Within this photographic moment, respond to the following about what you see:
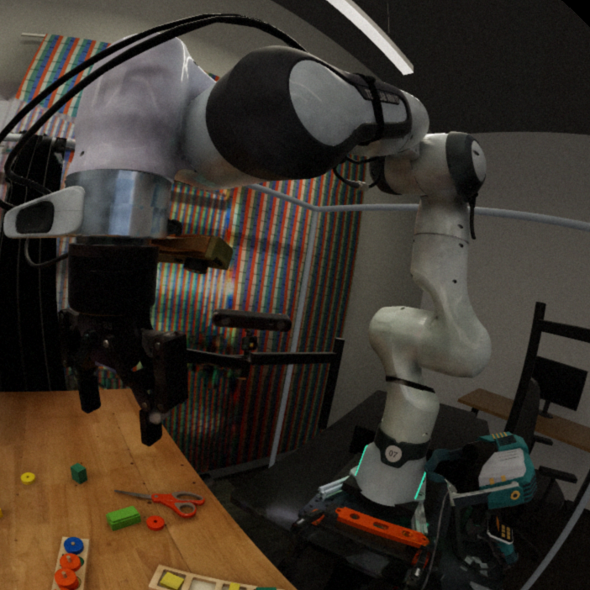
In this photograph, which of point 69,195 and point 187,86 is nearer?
point 69,195

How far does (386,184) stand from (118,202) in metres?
0.472

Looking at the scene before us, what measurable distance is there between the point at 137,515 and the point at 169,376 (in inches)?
18.41

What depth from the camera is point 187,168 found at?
0.232m

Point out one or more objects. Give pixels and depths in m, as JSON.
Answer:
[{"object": "orange spirit level", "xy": [406, 536], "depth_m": 0.422}, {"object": "scissors", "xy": [171, 497], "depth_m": 0.525}]

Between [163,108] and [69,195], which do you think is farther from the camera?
[163,108]

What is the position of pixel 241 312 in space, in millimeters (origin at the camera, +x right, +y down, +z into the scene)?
(-114, 36, 669)

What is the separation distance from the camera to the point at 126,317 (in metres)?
0.208

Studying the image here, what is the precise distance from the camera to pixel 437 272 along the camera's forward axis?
0.517 m

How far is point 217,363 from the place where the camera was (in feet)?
2.249

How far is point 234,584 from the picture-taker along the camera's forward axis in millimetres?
322

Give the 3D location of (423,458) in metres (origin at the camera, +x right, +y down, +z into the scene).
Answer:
(0.268, 0.316, 0.538)

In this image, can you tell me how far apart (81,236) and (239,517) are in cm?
186.7

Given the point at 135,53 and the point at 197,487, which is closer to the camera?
the point at 135,53

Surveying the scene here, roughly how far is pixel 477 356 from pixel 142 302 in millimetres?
502

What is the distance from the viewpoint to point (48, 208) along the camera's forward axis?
0.533 feet

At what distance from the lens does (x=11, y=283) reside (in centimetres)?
80.7

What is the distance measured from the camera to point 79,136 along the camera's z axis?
6.81 inches
